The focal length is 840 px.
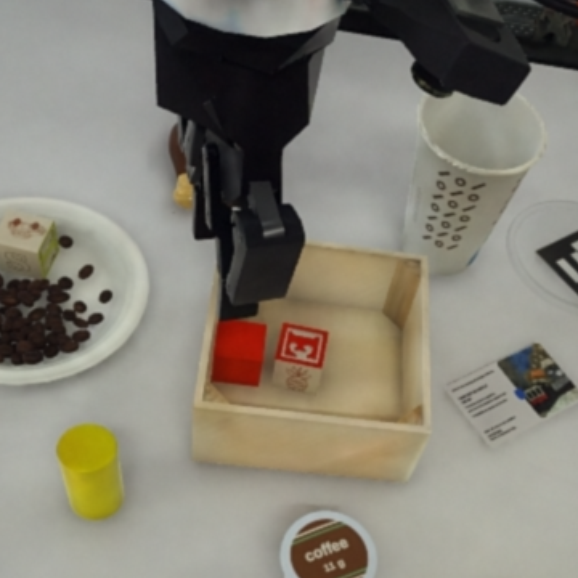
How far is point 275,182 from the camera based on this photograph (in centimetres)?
37.5

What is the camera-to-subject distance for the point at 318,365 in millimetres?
505

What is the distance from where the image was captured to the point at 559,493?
19.88 inches

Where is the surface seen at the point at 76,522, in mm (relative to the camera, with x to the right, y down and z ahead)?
(-118, 131, 463)

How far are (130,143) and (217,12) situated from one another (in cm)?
36.6

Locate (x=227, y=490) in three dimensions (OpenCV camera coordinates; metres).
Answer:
(-0.036, 0.119, 0.485)

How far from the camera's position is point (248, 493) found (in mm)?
485

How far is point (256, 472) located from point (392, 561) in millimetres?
96

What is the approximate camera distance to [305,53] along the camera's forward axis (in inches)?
13.52

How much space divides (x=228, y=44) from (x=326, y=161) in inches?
13.78

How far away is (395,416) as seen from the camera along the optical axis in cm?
52.4

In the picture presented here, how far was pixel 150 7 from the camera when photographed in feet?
2.531

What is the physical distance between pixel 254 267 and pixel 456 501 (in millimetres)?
218

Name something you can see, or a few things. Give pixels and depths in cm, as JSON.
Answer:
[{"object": "letter block", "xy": [26, 238], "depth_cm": 54.9}]

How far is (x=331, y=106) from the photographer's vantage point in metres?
0.717
